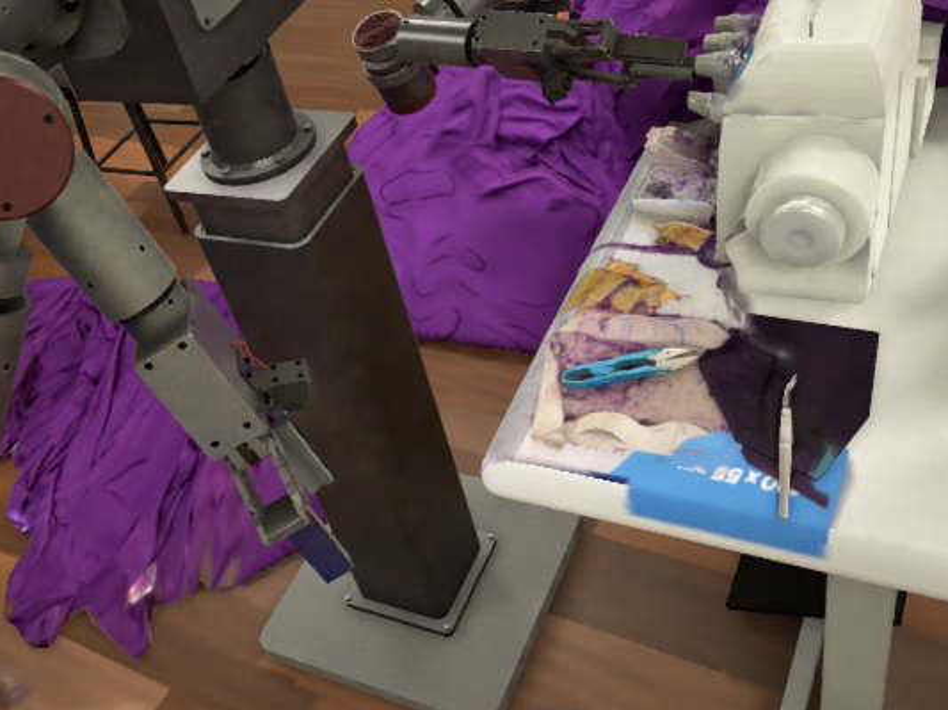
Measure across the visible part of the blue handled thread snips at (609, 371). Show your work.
Physical size: about 10.5 cm
Edges: (562, 382), (674, 357)
Size in the image = sqrt((674 - 562)^2 + (382 - 357)^2) = 115 px
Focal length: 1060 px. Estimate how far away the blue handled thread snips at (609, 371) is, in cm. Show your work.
Distance from the camera = focal length * physical size / size in the image = 1060 * 10.5 / 115 = 96.8 cm
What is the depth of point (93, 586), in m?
1.927
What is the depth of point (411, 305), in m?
2.197
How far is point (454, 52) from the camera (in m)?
1.112
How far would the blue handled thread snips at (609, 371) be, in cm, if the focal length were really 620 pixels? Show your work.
Distance from the camera = focal length * physical size / size in the image = 620 * 10.5 / 115 = 56.6 cm
